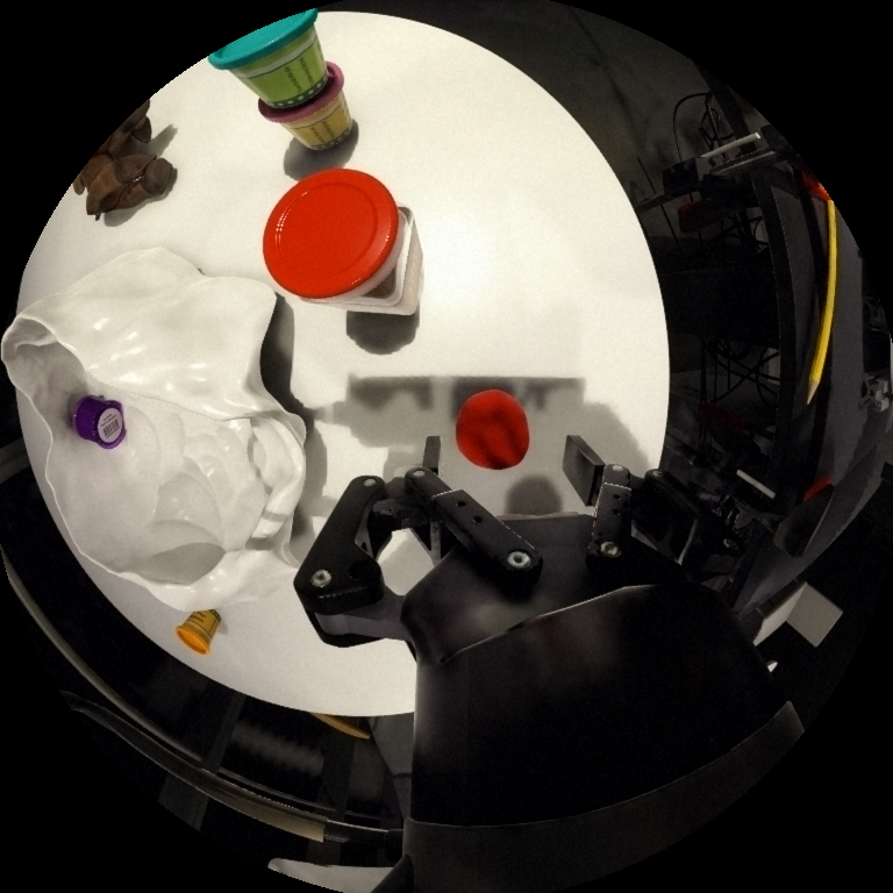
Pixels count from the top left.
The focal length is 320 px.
gripper tip distance to the white bag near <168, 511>	31 centimetres
lateral move to align with point <181, 511>	left by 29 centimetres
point <292, 129> offset from gripper (L/R)	left by 12 centimetres
depth of point <292, 129>	10 centimetres
point <191, 450> lateral offset from jaws	left by 24 centimetres
point <181, 511> distance from lens	23 centimetres
